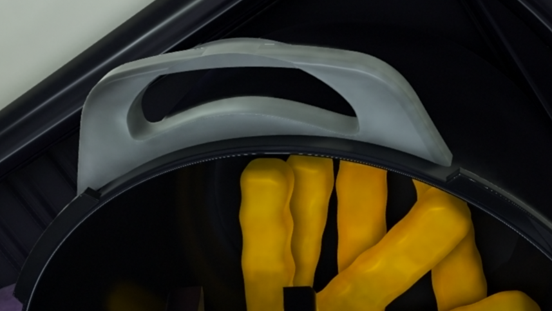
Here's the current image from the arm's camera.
- I'm trying to figure out if the surface at (x=188, y=188) or the surface at (x=341, y=152) is closer to the camera. Which?
= surface at (x=341, y=152)
- I'd like the distance from the camera to the surface at (x=17, y=69). [millimeters]
= 243
- Let me know the depth of the surface at (x=169, y=162). [millimeters]
= 137
- whats closer to the camera the surface at (x=343, y=131) or the surface at (x=467, y=273)
= surface at (x=343, y=131)
- What's the range from the camera to the surface at (x=455, y=132) in millimeters?
= 146
- Find the real distance, not the image one, between the surface at (x=455, y=132) and the surface at (x=343, y=131). [millimeters]
= 24
- If you measured straight from the surface at (x=169, y=162) to the surface at (x=188, y=188) with a ruler, what would you get in millimeters?
= 97
